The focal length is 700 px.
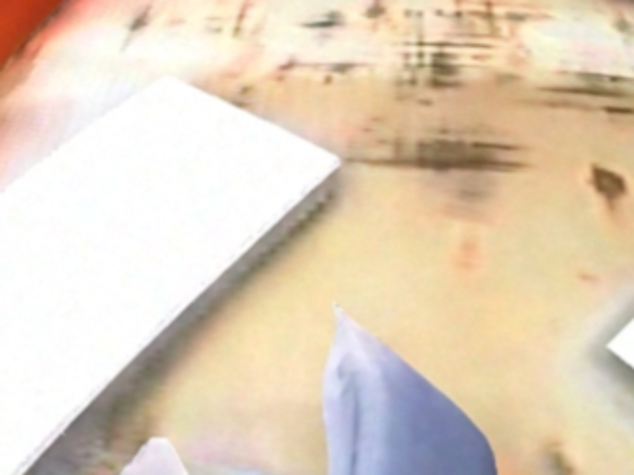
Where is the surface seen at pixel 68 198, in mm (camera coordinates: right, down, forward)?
(-121, -21, 324)

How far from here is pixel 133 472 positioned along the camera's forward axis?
0.17 metres

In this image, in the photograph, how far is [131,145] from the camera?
1.130 feet

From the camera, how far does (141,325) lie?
0.27 meters

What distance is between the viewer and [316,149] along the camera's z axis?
0.33 metres

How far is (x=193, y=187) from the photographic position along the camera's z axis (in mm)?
319

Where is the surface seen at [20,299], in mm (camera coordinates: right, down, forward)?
(-131, 24, 287)

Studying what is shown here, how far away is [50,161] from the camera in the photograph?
0.35 m

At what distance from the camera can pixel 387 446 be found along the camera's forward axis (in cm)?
15.0

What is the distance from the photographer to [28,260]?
30.2 cm

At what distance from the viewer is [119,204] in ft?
1.04
